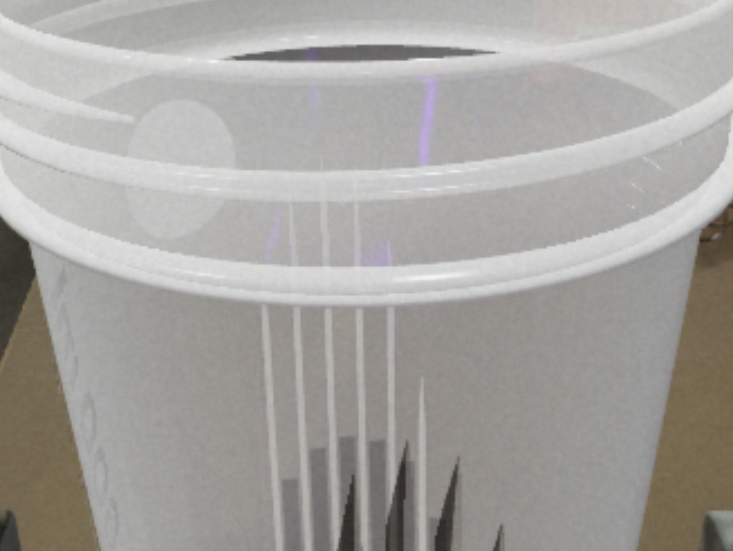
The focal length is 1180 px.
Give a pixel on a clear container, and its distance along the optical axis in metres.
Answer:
(447, 189), 0.104 metres

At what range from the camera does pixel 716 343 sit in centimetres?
33.1

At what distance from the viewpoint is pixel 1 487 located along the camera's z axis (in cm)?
27.1

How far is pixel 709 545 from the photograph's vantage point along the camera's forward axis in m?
0.146

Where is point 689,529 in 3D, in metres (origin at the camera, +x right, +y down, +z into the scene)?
(0.070, 0.055, 0.257)

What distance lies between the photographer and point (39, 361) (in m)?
0.324

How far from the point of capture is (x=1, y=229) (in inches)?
21.06

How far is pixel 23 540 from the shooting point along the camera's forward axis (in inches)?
9.98

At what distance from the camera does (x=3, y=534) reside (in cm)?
14.0

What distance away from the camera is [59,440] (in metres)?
0.289
